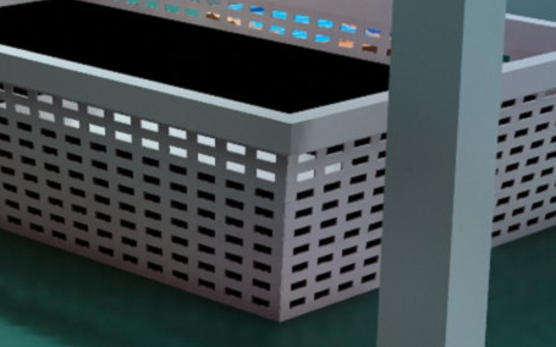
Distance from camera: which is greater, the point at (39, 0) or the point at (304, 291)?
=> The point at (39, 0).
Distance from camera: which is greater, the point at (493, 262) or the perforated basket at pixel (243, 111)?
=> The point at (493, 262).
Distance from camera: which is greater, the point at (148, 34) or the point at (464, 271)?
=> The point at (148, 34).
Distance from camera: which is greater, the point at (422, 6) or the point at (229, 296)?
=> The point at (229, 296).
